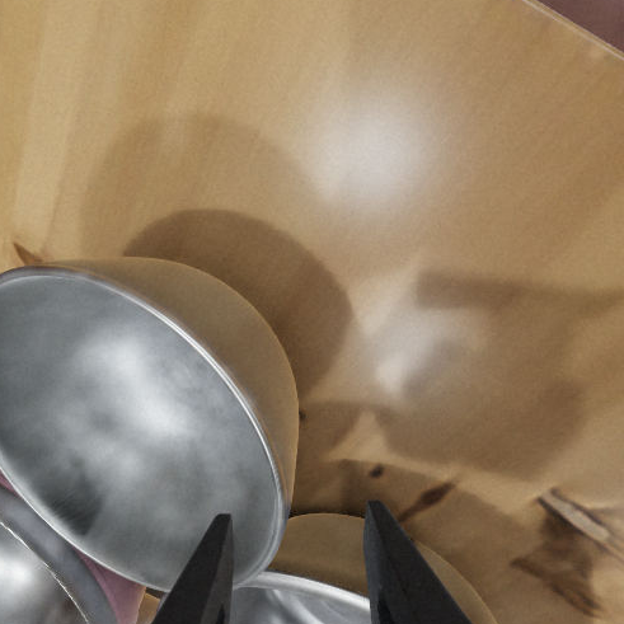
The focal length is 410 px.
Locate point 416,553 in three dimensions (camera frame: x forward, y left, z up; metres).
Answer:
(0.073, -0.017, -0.041)

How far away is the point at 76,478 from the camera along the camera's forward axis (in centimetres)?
15.6

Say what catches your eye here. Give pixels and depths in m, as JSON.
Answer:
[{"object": "small metal bowl", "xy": [128, 364], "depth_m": 0.161}]

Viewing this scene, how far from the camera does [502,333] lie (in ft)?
0.423

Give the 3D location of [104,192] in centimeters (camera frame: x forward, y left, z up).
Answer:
(15.2, 8.0, 4.6)

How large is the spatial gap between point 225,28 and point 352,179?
5.8 cm

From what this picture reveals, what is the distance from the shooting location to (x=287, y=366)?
0.127 meters

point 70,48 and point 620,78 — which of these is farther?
point 70,48

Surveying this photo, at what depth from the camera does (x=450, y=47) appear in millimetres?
103

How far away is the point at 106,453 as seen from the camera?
0.163 metres

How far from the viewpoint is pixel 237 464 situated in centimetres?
15.4

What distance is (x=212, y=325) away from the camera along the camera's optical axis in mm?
97

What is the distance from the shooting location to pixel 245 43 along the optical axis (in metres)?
0.116

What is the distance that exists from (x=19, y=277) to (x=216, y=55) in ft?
0.277

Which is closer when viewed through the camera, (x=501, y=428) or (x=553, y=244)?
(x=553, y=244)

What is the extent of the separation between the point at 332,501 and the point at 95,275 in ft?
0.455

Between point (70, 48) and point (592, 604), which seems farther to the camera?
point (592, 604)
